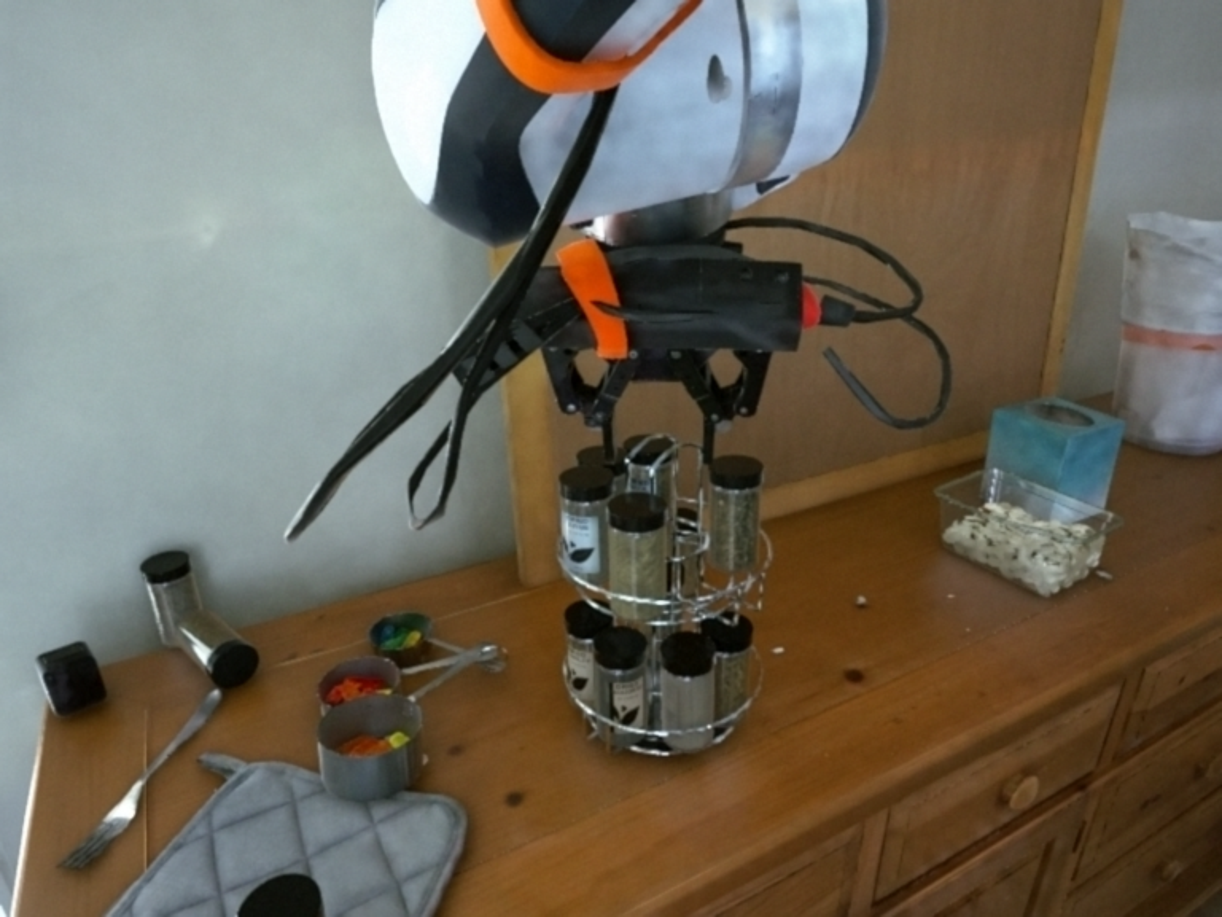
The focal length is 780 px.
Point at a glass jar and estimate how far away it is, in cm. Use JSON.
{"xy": [642, 572], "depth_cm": 57.6}
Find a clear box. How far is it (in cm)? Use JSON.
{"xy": [985, 548], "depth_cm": 91.9}
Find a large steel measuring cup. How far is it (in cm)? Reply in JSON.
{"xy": [369, 782], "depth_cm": 60.5}
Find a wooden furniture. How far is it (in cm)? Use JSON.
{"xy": [1109, 890], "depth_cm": 118.9}
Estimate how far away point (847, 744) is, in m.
0.68
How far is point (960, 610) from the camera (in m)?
0.85
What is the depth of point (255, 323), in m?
0.77
